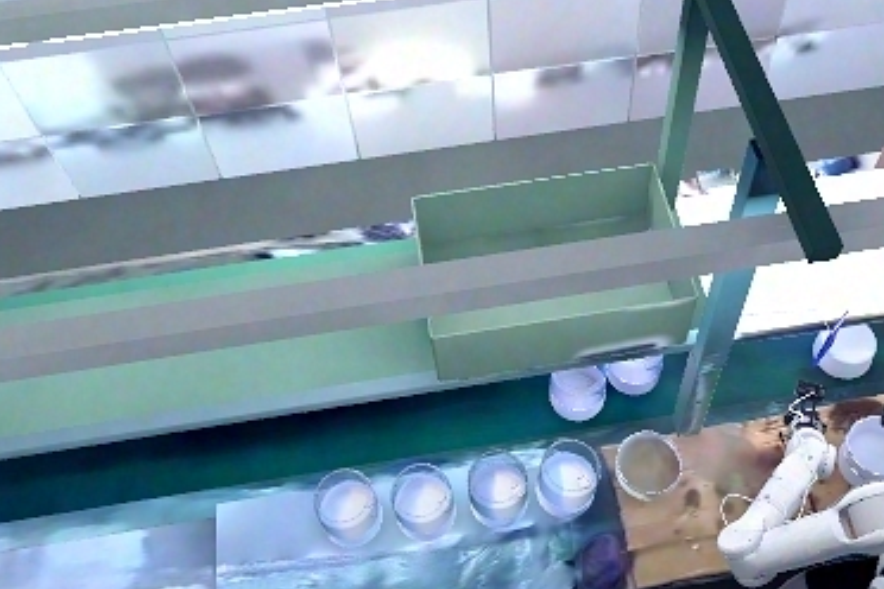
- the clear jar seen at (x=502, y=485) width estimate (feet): 0.5
